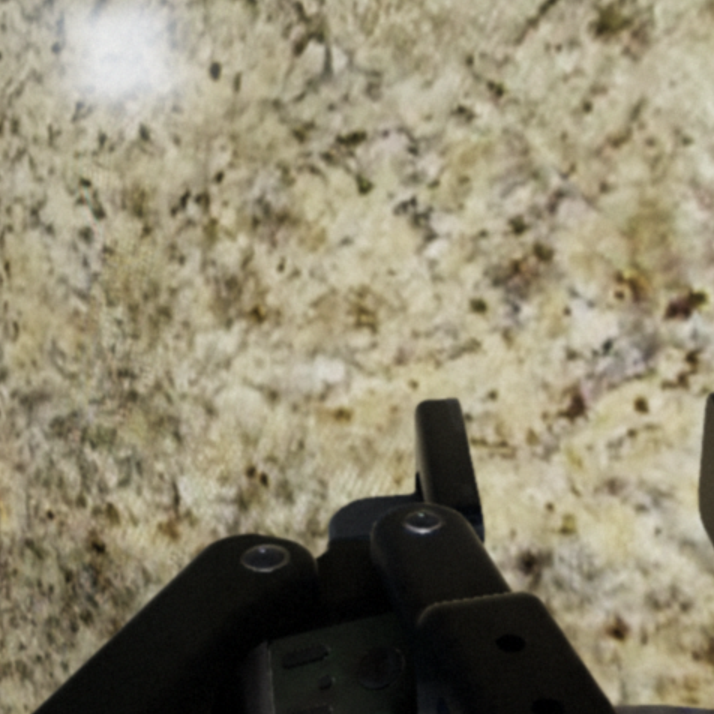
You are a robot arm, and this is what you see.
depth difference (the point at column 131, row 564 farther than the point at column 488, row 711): 292 millimeters
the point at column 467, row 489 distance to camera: 137 millimeters
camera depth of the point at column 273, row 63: 320 millimeters
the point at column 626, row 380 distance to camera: 261 millimeters
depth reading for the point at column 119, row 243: 368 millimeters
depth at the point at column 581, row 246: 265 millimeters
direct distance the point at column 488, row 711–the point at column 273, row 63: 263 millimeters
